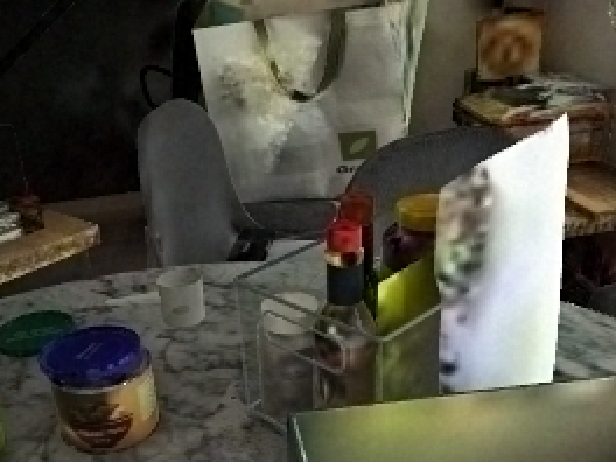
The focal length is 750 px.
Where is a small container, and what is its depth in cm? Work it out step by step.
Location: (87, 416)
Edge pixels: (58, 422), (153, 392)
Size in pixels = √((153 - 58)² + (422 - 392)²) = 100 px
True size ≈ 8.2 cm
Distance = focal length · true size / size in pixels = 750 · 8.2 / 100 = 61.5 cm
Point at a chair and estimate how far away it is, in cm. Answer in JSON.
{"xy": [166, 155], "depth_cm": 145.6}
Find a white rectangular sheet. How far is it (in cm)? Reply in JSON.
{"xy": [481, 297], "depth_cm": 51.7}
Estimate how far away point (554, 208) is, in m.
0.554
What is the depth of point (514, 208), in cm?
50.3
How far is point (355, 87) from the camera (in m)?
1.791
